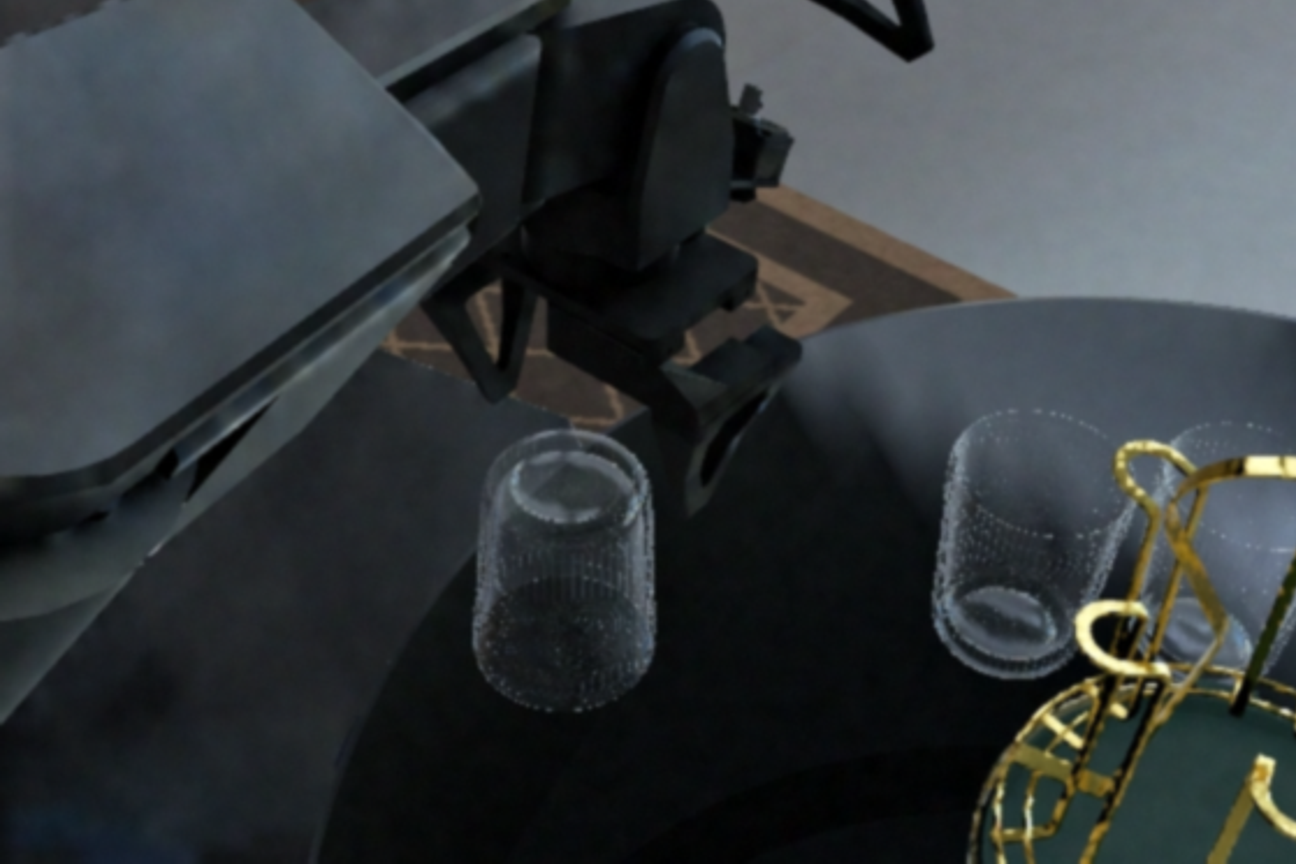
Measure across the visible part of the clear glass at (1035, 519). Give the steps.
Real span: about 11.7 cm
Opposite edges: (1009, 678), (1053, 412)
Span in the image = sqrt((1053 - 1009)^2 + (678 - 412)^2) = 270 px
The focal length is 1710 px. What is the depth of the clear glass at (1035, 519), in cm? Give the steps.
Distance from the camera = focal length * real span / span in the image = 1710 * 11.7 / 270 = 74.1 cm
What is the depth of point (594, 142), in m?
0.543
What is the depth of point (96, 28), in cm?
33.7
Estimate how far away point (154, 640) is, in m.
0.976
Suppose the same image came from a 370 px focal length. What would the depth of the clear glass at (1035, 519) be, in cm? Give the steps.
Distance from the camera = focal length * real span / span in the image = 370 * 11.7 / 270 = 16.0 cm
